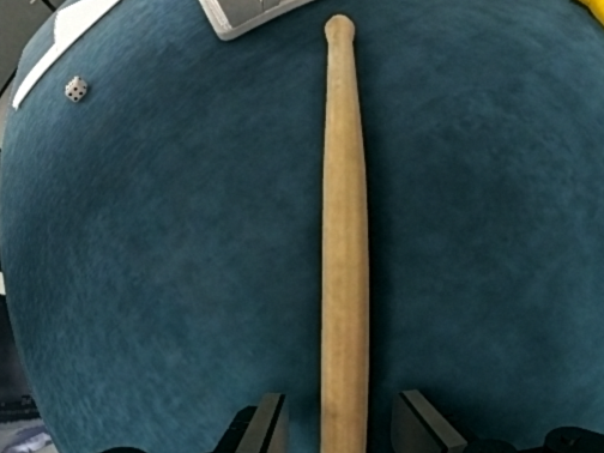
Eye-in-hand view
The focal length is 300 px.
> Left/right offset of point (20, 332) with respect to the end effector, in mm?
232 mm left.
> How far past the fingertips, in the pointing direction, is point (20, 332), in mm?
~56 mm.
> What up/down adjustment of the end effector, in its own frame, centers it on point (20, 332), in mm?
14 mm down.
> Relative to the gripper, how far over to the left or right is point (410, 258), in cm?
2.4 cm right.
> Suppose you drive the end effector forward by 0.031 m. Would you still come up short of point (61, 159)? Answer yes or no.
Yes.
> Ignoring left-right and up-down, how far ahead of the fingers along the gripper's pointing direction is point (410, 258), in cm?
~1.7 cm.
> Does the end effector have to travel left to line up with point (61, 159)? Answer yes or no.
Yes.
